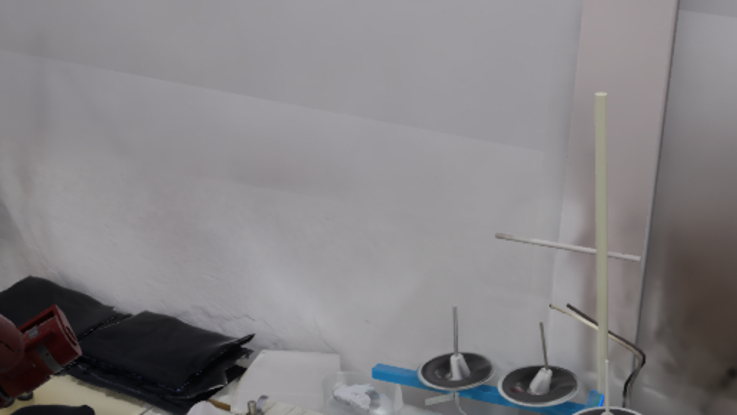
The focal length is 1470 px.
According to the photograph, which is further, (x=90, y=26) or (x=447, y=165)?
(x=90, y=26)

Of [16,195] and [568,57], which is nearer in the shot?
[568,57]

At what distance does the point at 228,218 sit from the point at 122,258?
0.25 m

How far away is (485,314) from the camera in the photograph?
7.612 feet

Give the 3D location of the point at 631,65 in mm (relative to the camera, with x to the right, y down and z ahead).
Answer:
(373, -202, 2085)

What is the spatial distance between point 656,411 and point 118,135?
1.03 metres

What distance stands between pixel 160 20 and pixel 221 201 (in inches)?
12.57

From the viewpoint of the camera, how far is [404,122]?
7.530ft

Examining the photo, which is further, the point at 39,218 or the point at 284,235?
the point at 39,218

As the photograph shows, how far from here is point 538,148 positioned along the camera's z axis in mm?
2203

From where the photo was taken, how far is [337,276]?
242.9 cm

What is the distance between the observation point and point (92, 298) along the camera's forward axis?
2607 mm

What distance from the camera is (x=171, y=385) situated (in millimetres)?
2317

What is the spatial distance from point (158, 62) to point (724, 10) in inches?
37.82

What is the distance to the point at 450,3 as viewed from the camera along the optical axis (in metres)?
2.21

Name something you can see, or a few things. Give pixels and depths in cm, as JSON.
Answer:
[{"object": "folded black garment", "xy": [153, 338], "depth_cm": 245.9}]

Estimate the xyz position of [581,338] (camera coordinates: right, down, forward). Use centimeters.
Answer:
(32.4, 19.9, 223.5)

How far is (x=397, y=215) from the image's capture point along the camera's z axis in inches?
92.35
